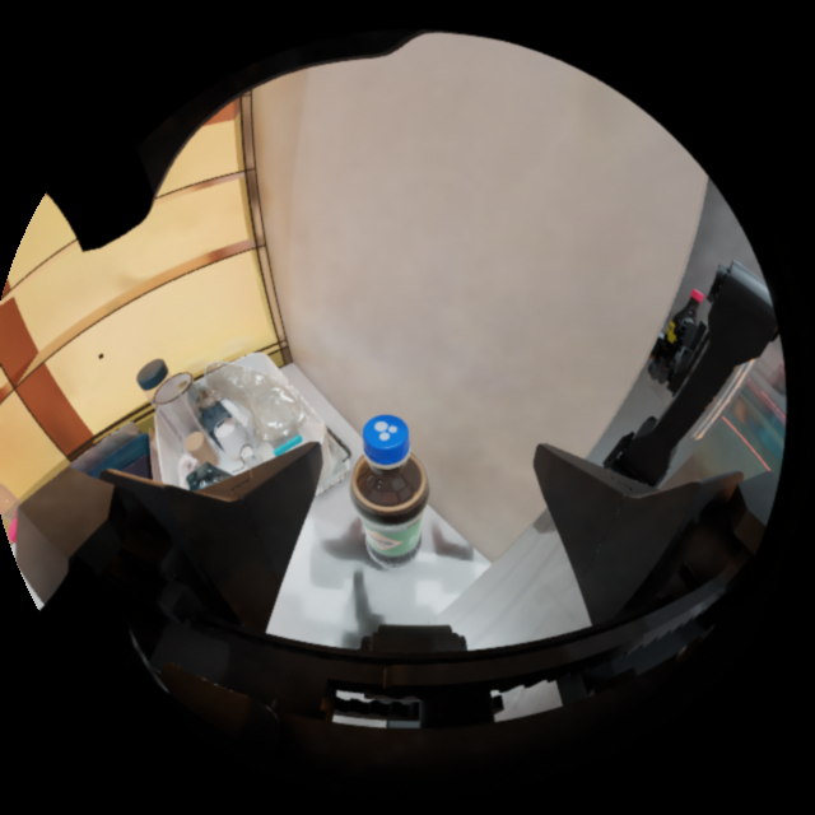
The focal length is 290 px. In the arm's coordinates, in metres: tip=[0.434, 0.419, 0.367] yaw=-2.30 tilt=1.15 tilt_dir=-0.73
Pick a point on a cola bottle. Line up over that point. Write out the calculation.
Cola bottle: pixel (392, 513)
Going straight down, the gripper lands at: (412, 587)
Offset right in the picture ≈ -0.019 m
Offset up in the picture ≈ 0.022 m
Picture right, in the arm's axes = (cos(yaw), sin(yaw)) = (cos(-2.30), sin(-2.30)) = (-0.666, -0.746)
Picture up, in the arm's axes = (-sin(yaw), cos(yaw)) = (0.746, -0.666)
Move = offset right · picture right + offset up · picture up = -0.019 · (-0.666, -0.746) + 0.022 · (0.746, -0.666) = (0.029, 0.000) m
Goal = tip + move = (0.434, 0.419) + (0.029, 0.000) = (0.463, 0.419) m
Length of the move = √(0.029² + 0.000²) = 0.029 m
Lined up to begin with (within 0.02 m)? 0.029 ≥ 0.02, so no
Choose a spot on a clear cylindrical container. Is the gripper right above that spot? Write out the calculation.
Clear cylindrical container: pixel (199, 446)
Going straight down, the gripper lands at: (412, 587)
Offset right in the picture ≈ -0.332 m
Offset up in the picture ≈ 0.148 m
Picture right, in the arm's axes = (cos(yaw), sin(yaw)) = (cos(-2.30), sin(-2.30)) = (-0.666, -0.746)
Picture up, in the arm's axes = (-sin(yaw), cos(yaw)) = (0.746, -0.666)
Move = offset right · picture right + offset up · picture up = -0.332 · (-0.666, -0.746) + 0.148 · (0.746, -0.666) = (0.332, 0.149) m
Goal = tip + move = (0.434, 0.419) + (0.332, 0.149) = (0.766, 0.568) m
Length of the move = √(0.332² + 0.149²) = 0.364 m
Lined up (within 0.02 m)? 0.364 ≥ 0.02, so no
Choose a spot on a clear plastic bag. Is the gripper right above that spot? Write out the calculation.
Clear plastic bag: pixel (276, 423)
Going straight down, the gripper lands at: (412, 587)
Offset right in the picture ≈ -0.197 m
Offset up in the picture ≈ 0.190 m
Picture right, in the arm's axes = (cos(yaw), sin(yaw)) = (cos(-2.30), sin(-2.30)) = (-0.666, -0.746)
Picture up, in the arm's axes = (-sin(yaw), cos(yaw)) = (0.746, -0.666)
Move = offset right · picture right + offset up · picture up = -0.197 · (-0.666, -0.746) + 0.190 · (0.746, -0.666) = (0.273, 0.020) m
Goal = tip + move = (0.434, 0.419) + (0.273, 0.020) = (0.707, 0.439) m
Length of the move = √(0.273² + 0.020²) = 0.274 m
Lined up (within 0.02 m)? 0.274 ≥ 0.02, so no
